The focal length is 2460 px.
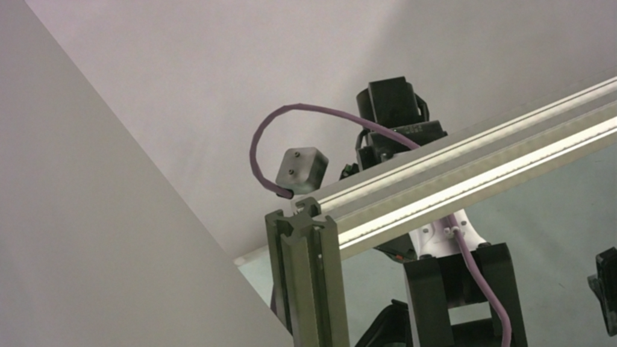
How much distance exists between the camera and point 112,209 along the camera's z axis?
1607 mm

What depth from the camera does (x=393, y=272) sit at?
278.7 cm

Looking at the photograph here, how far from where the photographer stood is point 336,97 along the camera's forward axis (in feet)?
9.19

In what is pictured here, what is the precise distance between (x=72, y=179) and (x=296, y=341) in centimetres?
36.9

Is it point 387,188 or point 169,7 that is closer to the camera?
point 387,188

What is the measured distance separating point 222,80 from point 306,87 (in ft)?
0.38

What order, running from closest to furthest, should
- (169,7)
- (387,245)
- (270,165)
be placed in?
(387,245) → (169,7) → (270,165)

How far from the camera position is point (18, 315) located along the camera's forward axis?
6.707 ft

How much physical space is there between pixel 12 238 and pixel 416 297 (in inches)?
13.90

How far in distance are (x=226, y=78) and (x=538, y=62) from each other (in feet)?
1.40

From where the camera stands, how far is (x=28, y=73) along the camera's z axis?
1684mm

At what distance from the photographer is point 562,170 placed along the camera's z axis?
9.514 feet

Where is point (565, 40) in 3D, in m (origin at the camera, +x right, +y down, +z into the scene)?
(0.306, -0.158, 2.929)

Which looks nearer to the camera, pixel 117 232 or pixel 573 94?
pixel 573 94

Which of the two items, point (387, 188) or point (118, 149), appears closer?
point (387, 188)

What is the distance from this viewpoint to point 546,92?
2960 mm

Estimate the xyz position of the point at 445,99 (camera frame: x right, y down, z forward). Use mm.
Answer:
(161, -87, 2885)

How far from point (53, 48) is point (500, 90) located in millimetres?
1386

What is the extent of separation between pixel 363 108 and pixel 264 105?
0.40m

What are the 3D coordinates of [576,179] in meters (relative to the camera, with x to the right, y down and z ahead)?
(0.314, 0.007, 2.883)

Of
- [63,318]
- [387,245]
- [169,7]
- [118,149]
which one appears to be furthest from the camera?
[169,7]

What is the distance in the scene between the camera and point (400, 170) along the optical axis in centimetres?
135.0

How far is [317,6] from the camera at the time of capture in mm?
2715
